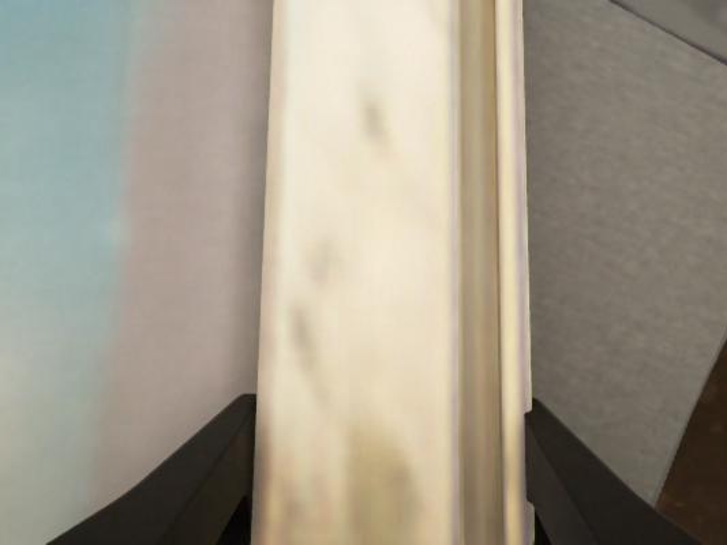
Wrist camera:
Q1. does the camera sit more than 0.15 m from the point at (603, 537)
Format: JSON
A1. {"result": false}

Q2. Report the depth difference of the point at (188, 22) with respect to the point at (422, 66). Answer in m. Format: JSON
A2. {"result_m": 0.029}

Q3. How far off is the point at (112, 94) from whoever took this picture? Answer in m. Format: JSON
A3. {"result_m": 0.140}

